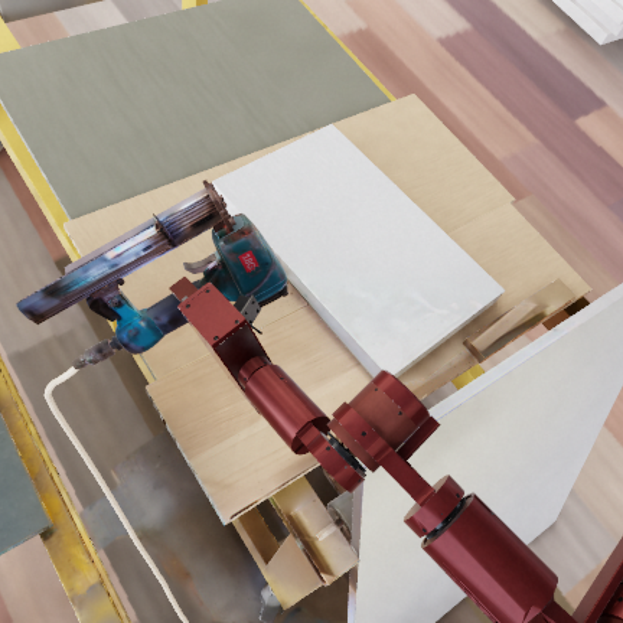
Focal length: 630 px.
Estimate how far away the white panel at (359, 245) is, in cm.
104.5
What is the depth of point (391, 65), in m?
2.250
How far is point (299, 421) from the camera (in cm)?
57.7
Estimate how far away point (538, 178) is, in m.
2.077
